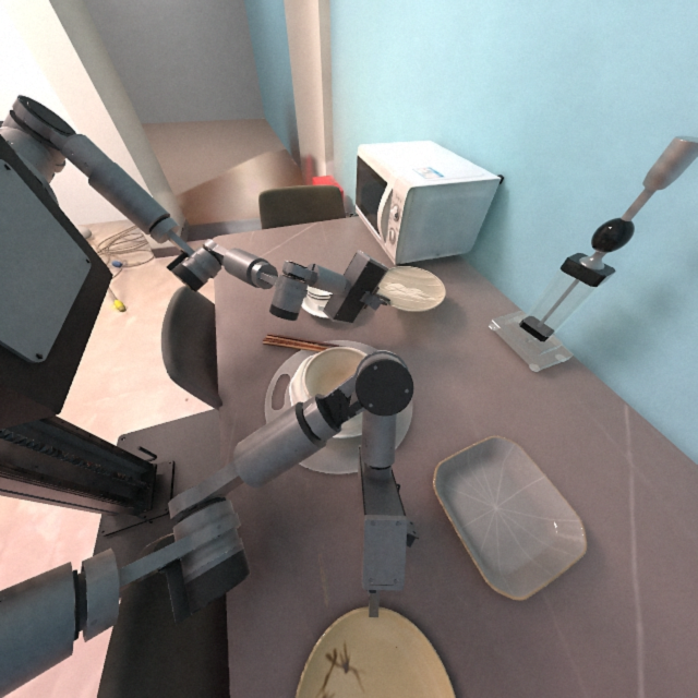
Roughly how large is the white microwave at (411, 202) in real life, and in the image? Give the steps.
Physical size ≈ 53.3 cm
Edge pixels: (355, 202), (490, 202)
Size in pixels = 490 - 355 = 135 px
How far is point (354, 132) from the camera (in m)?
1.776
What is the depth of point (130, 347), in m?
1.644
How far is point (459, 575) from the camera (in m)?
0.405
